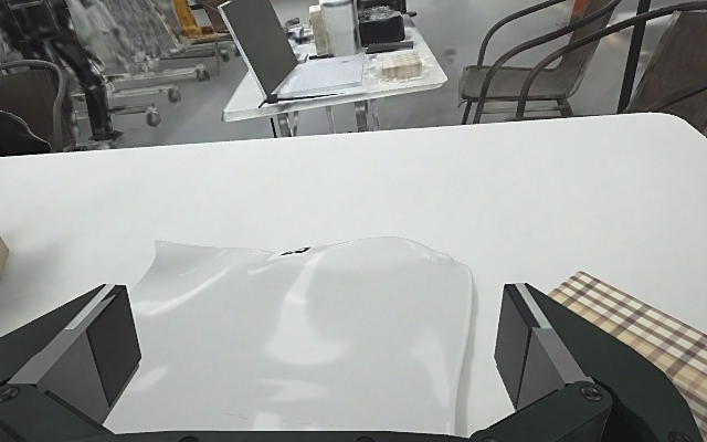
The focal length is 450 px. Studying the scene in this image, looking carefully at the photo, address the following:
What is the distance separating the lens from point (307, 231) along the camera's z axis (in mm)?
455

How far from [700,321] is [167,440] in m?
0.355

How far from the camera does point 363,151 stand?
0.598 meters

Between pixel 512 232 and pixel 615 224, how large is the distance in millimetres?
90

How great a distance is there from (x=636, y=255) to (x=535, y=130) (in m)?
0.265

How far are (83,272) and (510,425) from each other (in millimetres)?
471

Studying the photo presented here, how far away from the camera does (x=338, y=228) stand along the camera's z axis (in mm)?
452

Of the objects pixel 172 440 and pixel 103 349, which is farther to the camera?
pixel 103 349

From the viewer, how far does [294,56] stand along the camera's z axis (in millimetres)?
1394

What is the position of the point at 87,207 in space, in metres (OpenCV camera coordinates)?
(-0.336, -0.017, 0.566)

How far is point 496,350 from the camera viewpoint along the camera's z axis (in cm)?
13.3

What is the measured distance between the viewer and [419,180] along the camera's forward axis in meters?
0.513

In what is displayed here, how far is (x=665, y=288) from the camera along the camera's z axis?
0.329 meters

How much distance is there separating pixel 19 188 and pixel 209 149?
10.76 inches

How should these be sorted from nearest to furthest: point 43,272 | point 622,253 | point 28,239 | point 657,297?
point 657,297
point 622,253
point 43,272
point 28,239

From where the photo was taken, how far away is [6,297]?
42.6 cm

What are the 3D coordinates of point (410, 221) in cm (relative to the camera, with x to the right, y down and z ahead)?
(5.7, 0.1, 44.6)

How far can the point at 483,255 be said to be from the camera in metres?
0.387

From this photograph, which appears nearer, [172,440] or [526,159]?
[172,440]

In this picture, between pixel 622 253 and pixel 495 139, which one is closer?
pixel 622 253

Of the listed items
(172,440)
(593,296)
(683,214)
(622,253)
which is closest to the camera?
(172,440)

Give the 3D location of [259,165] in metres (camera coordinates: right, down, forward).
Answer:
(-0.128, -0.076, 0.606)

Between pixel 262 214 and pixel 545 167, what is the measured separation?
1.049ft
